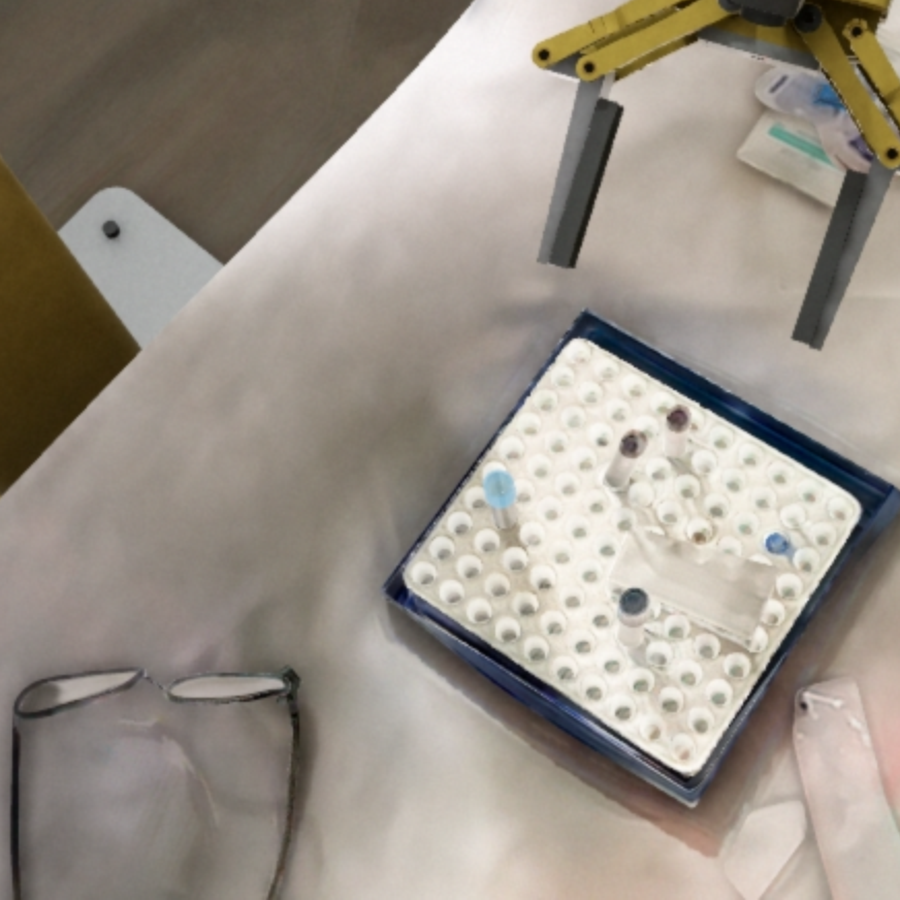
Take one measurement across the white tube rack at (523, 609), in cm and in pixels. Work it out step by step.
Physical size ≈ 16.7 cm
Edge pixels: (485, 455), (780, 643)
Size in the image = sqrt((780 - 485)^2 + (643 - 455)^2) = 350 px
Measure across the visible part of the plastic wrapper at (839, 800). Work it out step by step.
Physical size ≈ 3.5 cm
Edge pixels: (809, 810), (883, 786)
Size in the image = sqrt((883 - 809)^2 + (810 - 786)^2) = 78 px
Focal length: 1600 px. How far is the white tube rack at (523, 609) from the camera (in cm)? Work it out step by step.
Distance from the camera = focal length * physical size / size in the image = 1600 * 16.7 / 350 = 76.3 cm
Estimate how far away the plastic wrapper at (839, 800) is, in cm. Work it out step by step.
Distance from the camera = focal length * physical size / size in the image = 1600 * 3.5 / 78 = 71.8 cm
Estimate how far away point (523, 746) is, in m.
0.762
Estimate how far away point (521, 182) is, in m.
0.866
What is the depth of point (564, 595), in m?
0.776
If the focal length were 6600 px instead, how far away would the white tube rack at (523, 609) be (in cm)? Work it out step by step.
Distance from the camera = focal length * physical size / size in the image = 6600 * 16.7 / 350 = 314.9 cm
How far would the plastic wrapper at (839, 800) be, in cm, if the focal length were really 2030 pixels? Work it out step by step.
Distance from the camera = focal length * physical size / size in the image = 2030 * 3.5 / 78 = 91.1 cm
